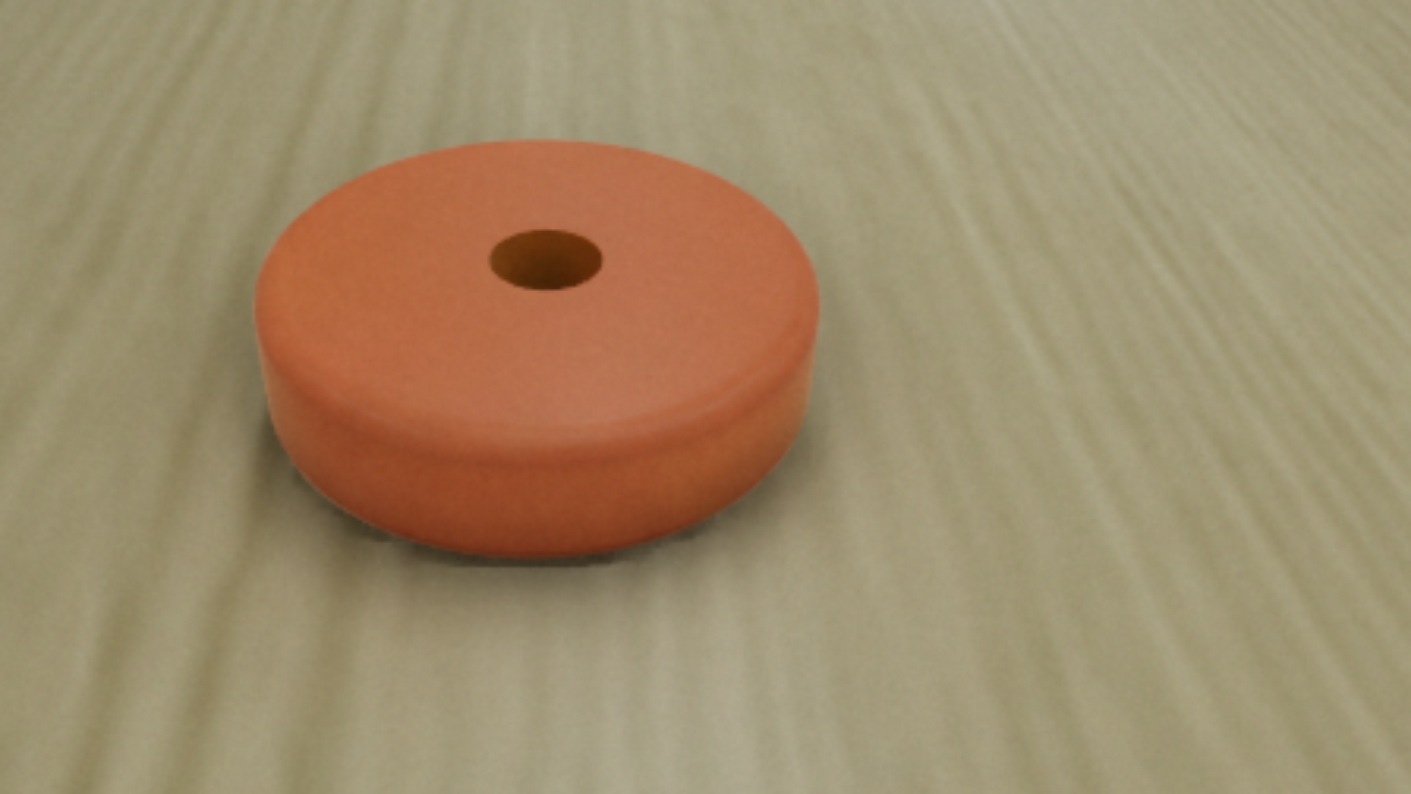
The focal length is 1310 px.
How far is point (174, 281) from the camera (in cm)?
9.8
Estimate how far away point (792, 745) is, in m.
0.072
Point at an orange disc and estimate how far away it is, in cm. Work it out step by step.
Location: (467, 341)
Edges: (258, 348), (815, 348)
Size in pixels = 815 - 258 = 557 px
Real size ≈ 3.4 cm
Depth = focal length * real size / size in pixels = 1310 * 3.4 / 557 = 8.0 cm
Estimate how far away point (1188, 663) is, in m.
0.080
